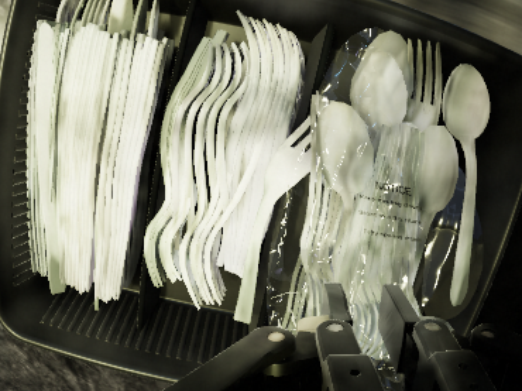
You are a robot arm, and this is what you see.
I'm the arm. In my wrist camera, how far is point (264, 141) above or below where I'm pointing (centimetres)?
6.5 up

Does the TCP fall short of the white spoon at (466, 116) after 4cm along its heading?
Yes

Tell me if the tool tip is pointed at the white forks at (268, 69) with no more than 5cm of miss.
No

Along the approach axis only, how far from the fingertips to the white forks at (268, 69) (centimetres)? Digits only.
6.5

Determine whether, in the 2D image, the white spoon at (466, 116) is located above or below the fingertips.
Above

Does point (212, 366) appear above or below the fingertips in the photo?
Below

